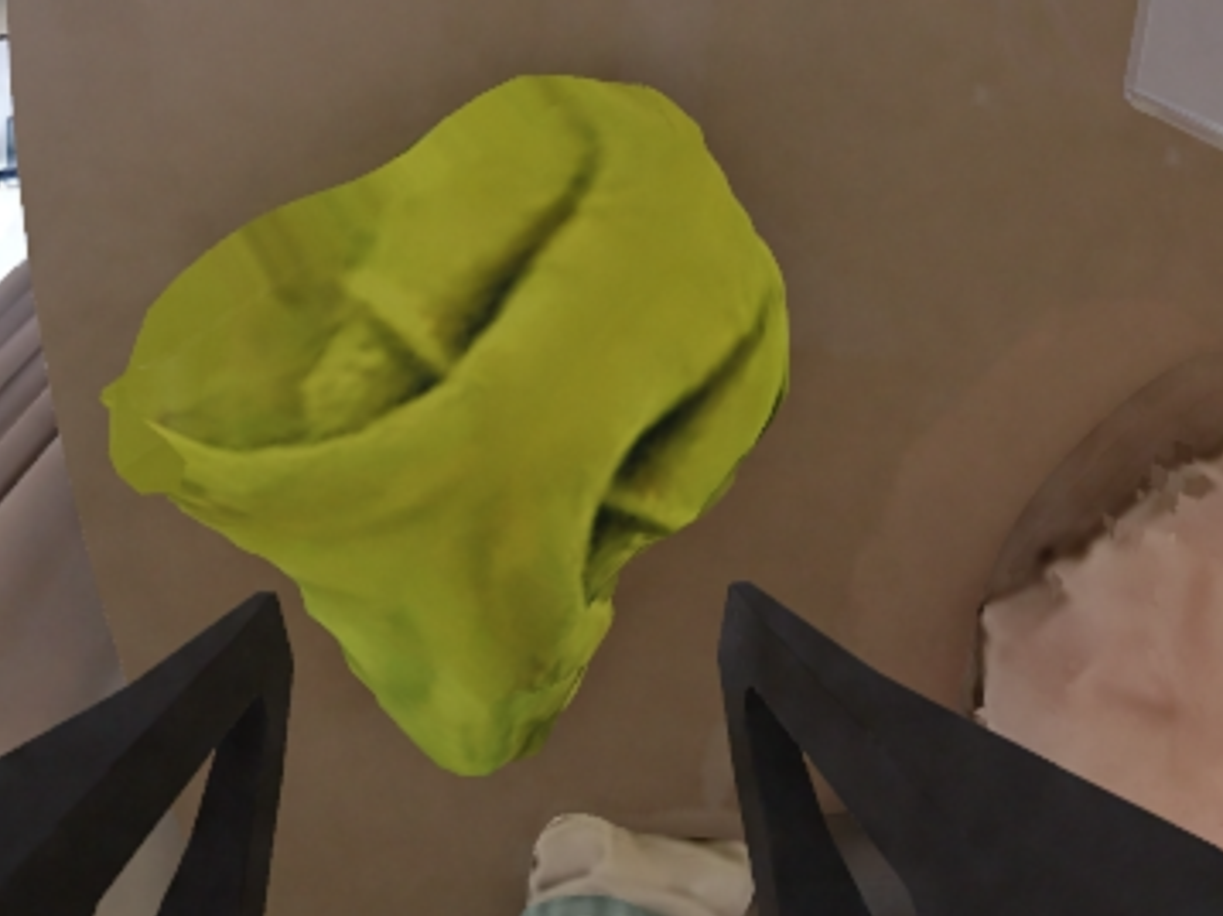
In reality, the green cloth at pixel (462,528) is 11 cm wide.
